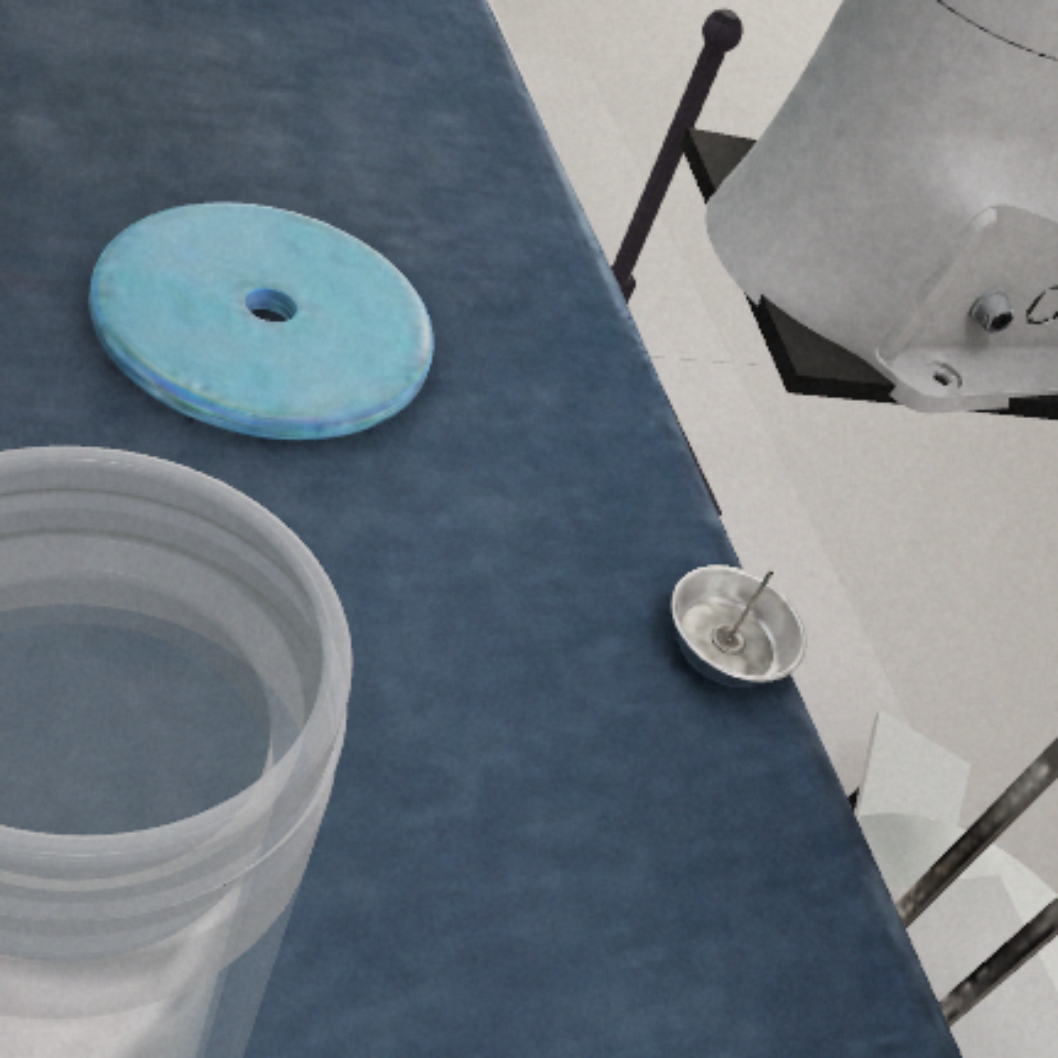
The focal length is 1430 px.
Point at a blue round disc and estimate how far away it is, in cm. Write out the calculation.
Location: (258, 369)
Endpoints: (95, 266), (426, 376)
Size in the image = sqrt((426 - 95)**2 + (376 - 266)**2) = 349 px
Physical size ~ 11.4 cm
Depth = focal length * physical size / size in the image = 1430 * 11.4 / 349 = 46.7 cm
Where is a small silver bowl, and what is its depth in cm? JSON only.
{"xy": [725, 641], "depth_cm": 46.8}
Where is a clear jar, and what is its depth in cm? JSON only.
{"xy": [173, 742], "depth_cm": 22.1}
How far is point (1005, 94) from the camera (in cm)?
53.3
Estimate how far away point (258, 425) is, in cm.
45.8
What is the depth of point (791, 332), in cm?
59.4
